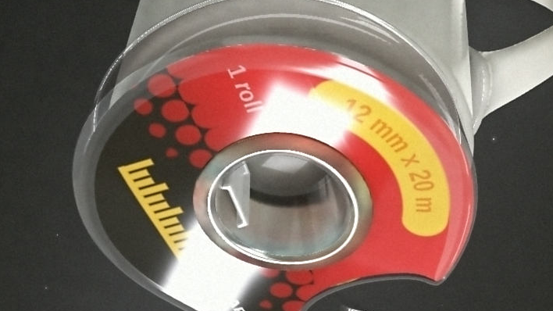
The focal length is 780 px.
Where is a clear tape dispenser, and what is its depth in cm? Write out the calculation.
Location: (165, 202)
Opposite edges: (73, 189), (478, 189)
Apparent size = 478 - 73 = 405 px
True size: about 6.7 cm
Distance from the camera = focal length * true size / apparent size = 780 * 6.7 / 405 = 12.9 cm
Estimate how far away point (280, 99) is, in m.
0.119
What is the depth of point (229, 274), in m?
0.142
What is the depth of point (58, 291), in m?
0.362
